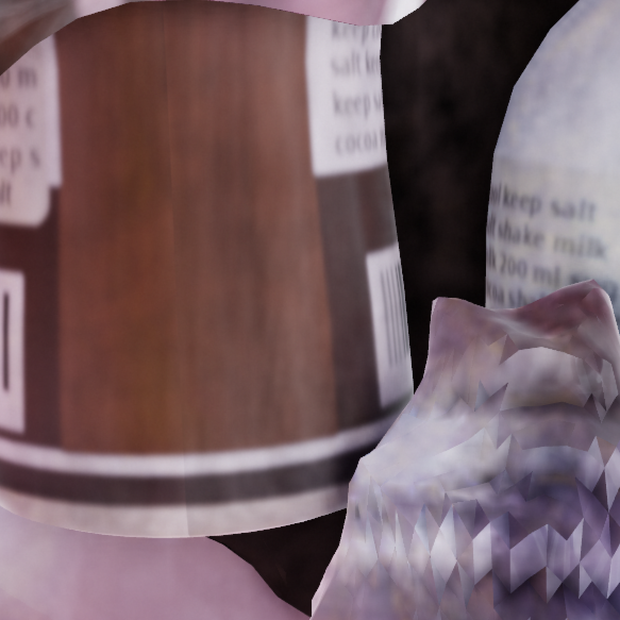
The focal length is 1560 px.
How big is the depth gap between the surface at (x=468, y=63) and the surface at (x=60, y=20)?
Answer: 6.9 centimeters
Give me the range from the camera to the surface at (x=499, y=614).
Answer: 16.0 centimeters
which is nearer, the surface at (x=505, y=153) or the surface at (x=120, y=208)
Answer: The surface at (x=120, y=208)
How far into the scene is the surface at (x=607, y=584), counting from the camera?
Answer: 16.3 centimeters
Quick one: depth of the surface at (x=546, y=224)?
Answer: 19.1 centimeters
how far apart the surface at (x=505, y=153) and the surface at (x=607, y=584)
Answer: 6.2 centimeters
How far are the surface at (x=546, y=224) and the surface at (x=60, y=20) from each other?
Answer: 7.4 centimeters
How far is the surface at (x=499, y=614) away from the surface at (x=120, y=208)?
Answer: 5.8 centimeters
